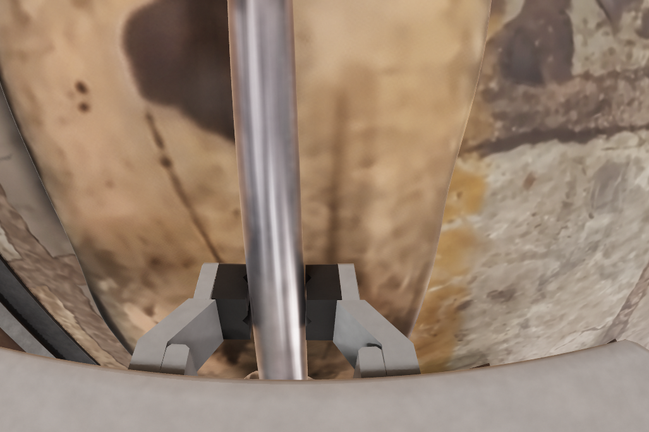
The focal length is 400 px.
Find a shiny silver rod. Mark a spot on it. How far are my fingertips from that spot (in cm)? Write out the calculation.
Where the fingertips would meet: at (279, 276), depth: about 12.5 cm
Shiny silver rod: at (266, 247), depth: about 9.3 cm
Forward = object depth - fingertip depth = 9.3 - 12.5 = -3.2 cm
Right of the fingertips: about -0.1 cm
Down from the fingertips: about -1.3 cm
Total distance = sqrt(forward^2 + right^2 + down^2) = sqrt((-3.2)^2 + (-0.1)^2 + (-1.3)^2) = 3.5 cm
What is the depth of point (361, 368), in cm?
8.4
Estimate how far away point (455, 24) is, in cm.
10.9
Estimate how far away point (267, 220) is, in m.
0.09
